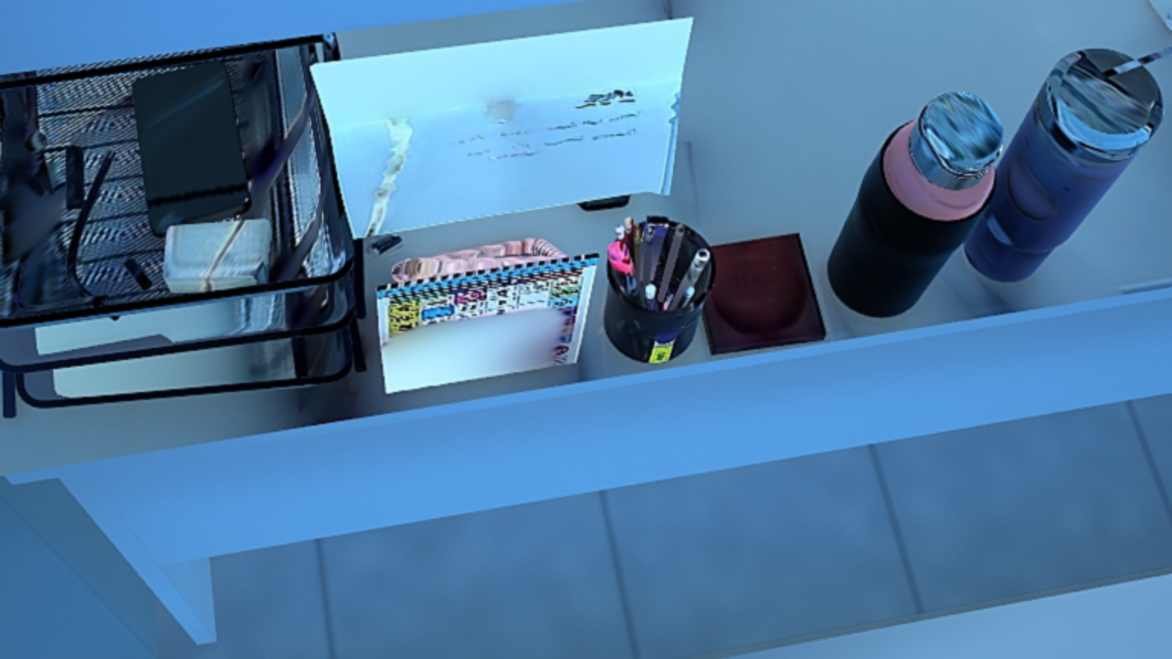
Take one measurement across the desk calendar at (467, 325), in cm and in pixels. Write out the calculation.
True size: about 16.2 cm
Edges: (380, 339), (587, 306)
Size in the image = sqrt((587 - 380)^2 + (339 - 306)^2) = 210 px
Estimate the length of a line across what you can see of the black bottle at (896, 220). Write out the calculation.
True size: about 8.8 cm
Edges: (856, 198), (952, 253)
Size in the image = sqrt((952 - 856)^2 + (253 - 198)^2) = 111 px
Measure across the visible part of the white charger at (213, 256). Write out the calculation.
True size: about 7.7 cm
Edges: (165, 260), (271, 252)
Size in the image = sqrt((271 - 165)^2 + (260 - 252)^2) = 106 px
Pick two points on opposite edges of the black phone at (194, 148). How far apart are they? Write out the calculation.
True size: about 7.7 cm
Edges: (140, 158), (241, 140)
Size in the image = sqrt((241 - 140)^2 + (158 - 140)^2) = 103 px
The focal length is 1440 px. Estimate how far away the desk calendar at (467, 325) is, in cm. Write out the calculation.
Distance from the camera = focal length * true size / size in the image = 1440 * 16.2 / 210 = 111.1 cm
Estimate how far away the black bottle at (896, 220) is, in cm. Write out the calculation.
Distance from the camera = focal length * true size / size in the image = 1440 * 8.8 / 111 = 114.2 cm
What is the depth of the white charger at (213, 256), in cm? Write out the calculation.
Distance from the camera = focal length * true size / size in the image = 1440 * 7.7 / 106 = 104.6 cm
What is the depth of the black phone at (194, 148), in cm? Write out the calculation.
Distance from the camera = focal length * true size / size in the image = 1440 * 7.7 / 103 = 107.7 cm
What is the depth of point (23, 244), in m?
1.089
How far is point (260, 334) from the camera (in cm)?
108.0
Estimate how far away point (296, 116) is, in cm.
115.0
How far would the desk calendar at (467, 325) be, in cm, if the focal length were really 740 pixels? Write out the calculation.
Distance from the camera = focal length * true size / size in the image = 740 * 16.2 / 210 = 57.1 cm
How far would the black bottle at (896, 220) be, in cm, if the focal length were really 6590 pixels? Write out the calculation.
Distance from the camera = focal length * true size / size in the image = 6590 * 8.8 / 111 = 522.5 cm
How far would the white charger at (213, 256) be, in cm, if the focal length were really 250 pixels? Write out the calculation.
Distance from the camera = focal length * true size / size in the image = 250 * 7.7 / 106 = 18.2 cm
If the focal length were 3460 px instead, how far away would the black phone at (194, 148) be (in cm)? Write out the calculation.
Distance from the camera = focal length * true size / size in the image = 3460 * 7.7 / 103 = 258.7 cm
